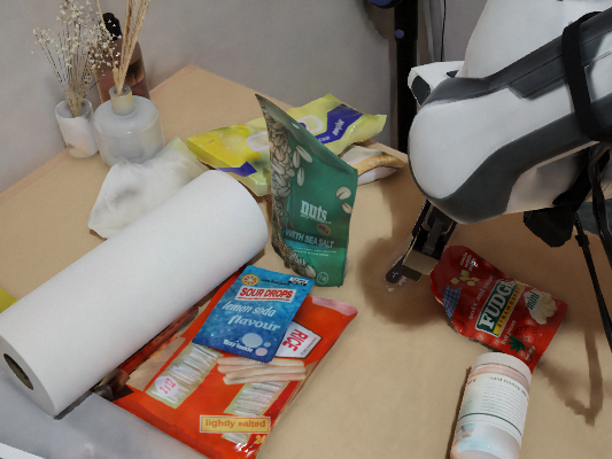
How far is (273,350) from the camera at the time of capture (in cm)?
76.8

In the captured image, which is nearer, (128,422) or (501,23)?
(501,23)

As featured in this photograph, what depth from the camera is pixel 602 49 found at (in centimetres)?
41.0

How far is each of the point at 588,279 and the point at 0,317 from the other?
0.604 meters

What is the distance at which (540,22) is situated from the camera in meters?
0.558

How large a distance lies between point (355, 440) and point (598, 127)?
16.44 inches

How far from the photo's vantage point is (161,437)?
73.7 cm

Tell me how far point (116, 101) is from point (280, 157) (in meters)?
0.265

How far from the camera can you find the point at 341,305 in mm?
819

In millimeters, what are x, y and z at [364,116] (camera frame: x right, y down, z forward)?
(73, -140, 986)

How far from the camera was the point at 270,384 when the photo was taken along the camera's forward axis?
29.32 inches

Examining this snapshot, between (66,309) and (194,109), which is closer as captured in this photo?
(66,309)

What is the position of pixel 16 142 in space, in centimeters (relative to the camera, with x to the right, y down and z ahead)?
(-36.2, -10.9, 100.0)

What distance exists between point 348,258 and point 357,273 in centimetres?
2.0

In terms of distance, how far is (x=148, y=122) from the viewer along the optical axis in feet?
3.233

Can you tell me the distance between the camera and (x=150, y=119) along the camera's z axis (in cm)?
98.8

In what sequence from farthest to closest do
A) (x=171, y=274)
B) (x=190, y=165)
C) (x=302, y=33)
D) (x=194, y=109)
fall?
(x=302, y=33)
(x=194, y=109)
(x=190, y=165)
(x=171, y=274)
